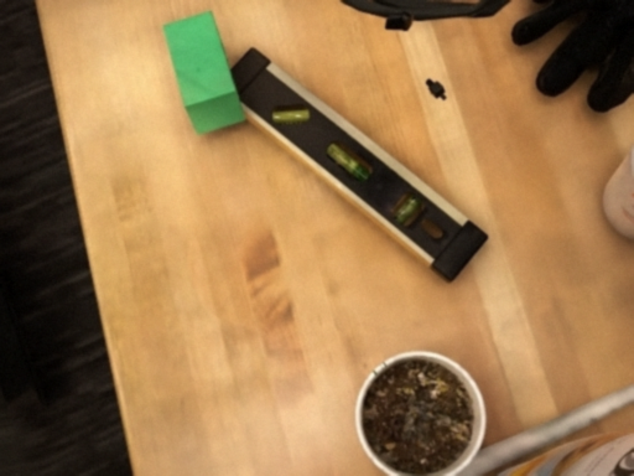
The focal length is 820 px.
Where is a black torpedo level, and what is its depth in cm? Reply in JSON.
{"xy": [316, 120], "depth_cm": 59.6}
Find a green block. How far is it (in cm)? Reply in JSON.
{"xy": [214, 89], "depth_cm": 56.1}
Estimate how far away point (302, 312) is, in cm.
58.2
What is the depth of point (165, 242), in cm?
59.4
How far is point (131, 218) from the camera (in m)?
0.60
